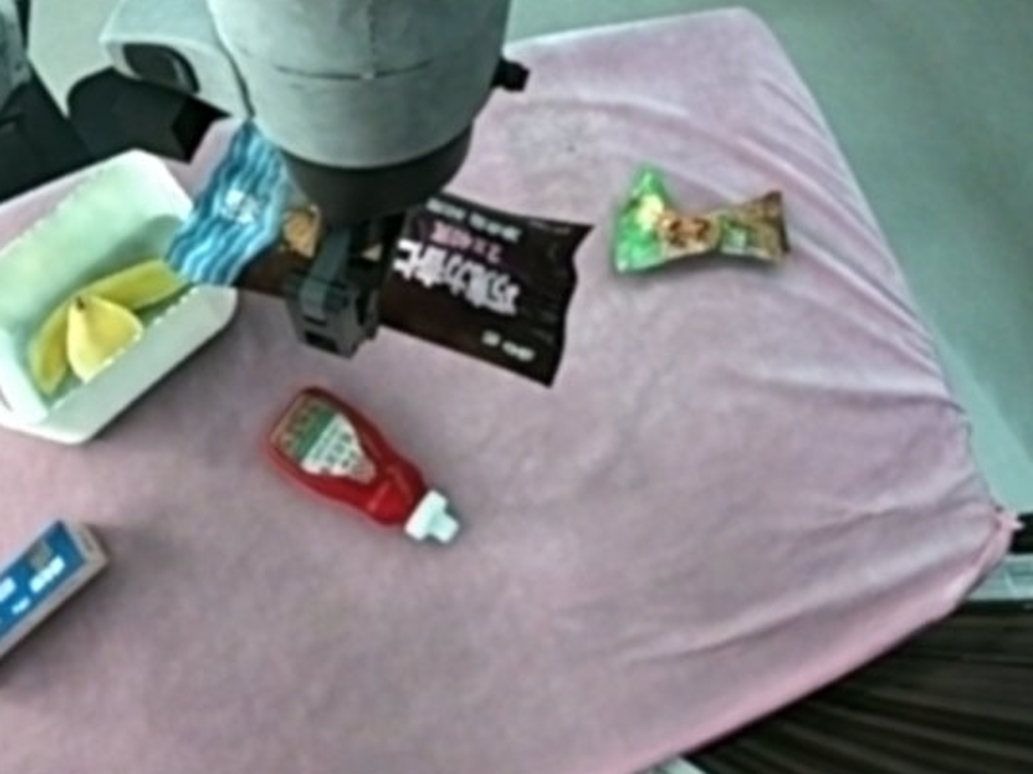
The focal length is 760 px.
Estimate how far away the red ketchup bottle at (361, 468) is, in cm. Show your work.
True size ≈ 14.0 cm
Endpoints: (280, 414), (418, 506)
Size in pixels = √((418 − 280)² + (506 − 414)²) = 166 px
Distance from the camera = focal length × true size / size in pixels = 760 × 14.0 / 166 = 64.1 cm
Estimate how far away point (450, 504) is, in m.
0.651
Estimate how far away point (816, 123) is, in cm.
80.6
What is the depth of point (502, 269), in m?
0.368
